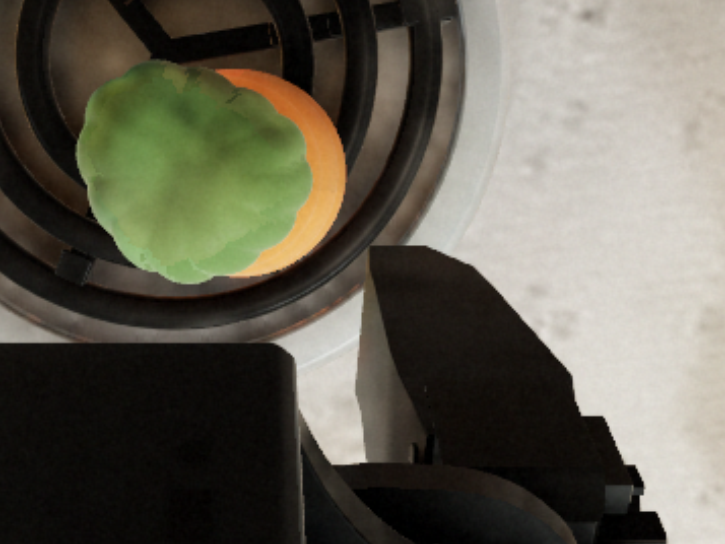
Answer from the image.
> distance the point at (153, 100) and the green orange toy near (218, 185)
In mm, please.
about 16 mm
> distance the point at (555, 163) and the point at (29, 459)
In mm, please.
about 181 mm
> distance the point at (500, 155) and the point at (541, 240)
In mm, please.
about 19 mm
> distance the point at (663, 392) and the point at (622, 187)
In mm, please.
about 43 mm
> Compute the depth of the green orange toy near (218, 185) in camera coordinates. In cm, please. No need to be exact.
about 16 cm
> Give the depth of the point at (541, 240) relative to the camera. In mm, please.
about 234 mm
